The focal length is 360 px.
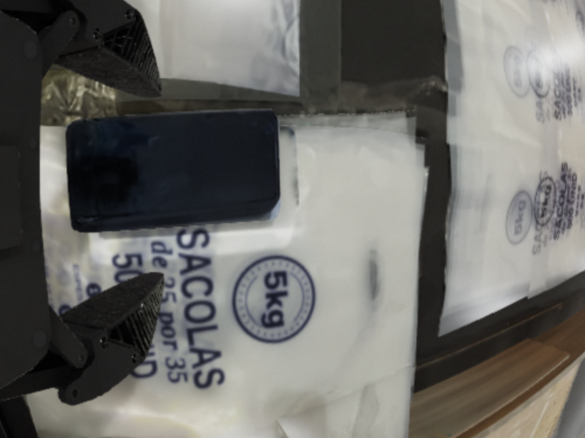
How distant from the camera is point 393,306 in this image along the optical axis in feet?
1.041

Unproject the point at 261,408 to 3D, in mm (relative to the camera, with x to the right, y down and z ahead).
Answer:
(-26, 154, 261)

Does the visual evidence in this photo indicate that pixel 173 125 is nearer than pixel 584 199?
Yes

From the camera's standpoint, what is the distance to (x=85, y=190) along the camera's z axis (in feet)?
0.670

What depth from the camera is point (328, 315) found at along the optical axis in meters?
0.291

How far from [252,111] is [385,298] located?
20.2 centimetres

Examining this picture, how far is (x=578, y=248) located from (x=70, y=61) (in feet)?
2.399

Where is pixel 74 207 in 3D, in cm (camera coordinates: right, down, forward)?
(-14.3, -0.6, 20.3)

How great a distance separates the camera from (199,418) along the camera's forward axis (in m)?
0.242

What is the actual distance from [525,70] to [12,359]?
21.43 inches

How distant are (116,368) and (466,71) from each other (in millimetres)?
399

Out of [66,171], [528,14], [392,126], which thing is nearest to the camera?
[66,171]

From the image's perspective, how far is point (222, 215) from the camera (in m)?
0.243

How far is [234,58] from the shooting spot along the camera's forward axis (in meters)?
0.240

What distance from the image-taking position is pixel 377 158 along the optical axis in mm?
292

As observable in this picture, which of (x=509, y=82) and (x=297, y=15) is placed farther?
(x=509, y=82)

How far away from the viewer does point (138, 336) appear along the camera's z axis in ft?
0.451
